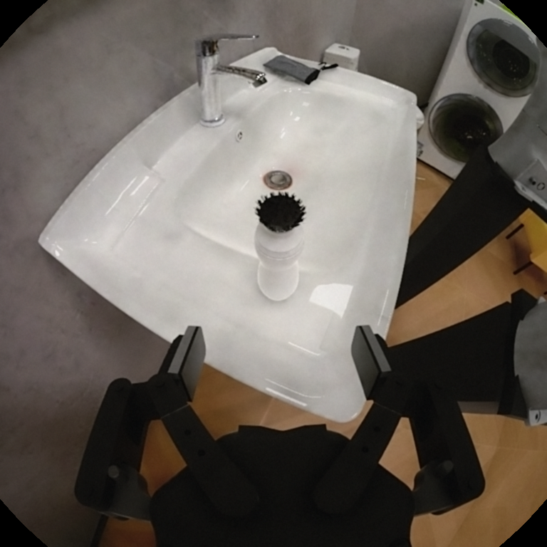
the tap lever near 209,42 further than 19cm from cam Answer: Yes.
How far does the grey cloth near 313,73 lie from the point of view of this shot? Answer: 51.6cm.
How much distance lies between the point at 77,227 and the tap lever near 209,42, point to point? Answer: 36.3cm.
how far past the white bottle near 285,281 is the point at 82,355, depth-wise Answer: 18.5cm.
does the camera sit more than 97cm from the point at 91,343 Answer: No.
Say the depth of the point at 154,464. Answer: 75.2cm.
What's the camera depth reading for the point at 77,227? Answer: 27.9cm.
